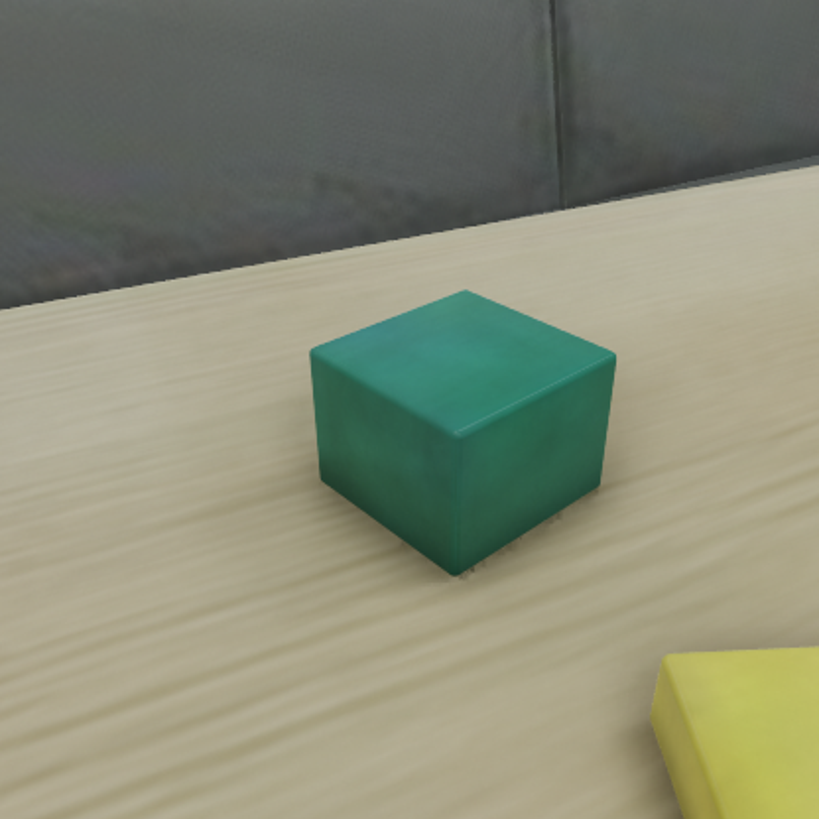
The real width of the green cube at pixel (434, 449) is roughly 4.8 cm.
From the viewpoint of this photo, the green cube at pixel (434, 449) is 11.4 cm away.
